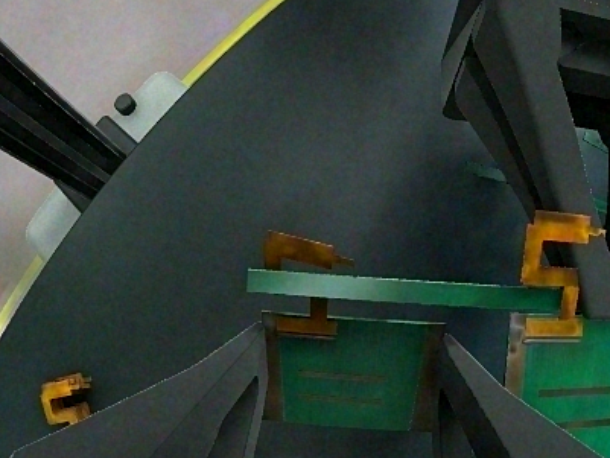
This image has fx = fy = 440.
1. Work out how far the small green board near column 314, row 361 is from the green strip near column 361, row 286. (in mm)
Best guess: 30 millimeters.
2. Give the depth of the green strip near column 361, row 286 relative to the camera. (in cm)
I'd estimate 9.3 centimeters.
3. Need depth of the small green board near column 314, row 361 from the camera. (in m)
Roughly 0.111 meters from the viewpoint.
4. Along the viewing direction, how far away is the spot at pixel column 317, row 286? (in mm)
The spot at pixel column 317, row 286 sits about 94 millimeters away.
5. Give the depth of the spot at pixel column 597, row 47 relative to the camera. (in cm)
Close to 8.7 centimeters.
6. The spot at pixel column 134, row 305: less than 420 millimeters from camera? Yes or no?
Yes
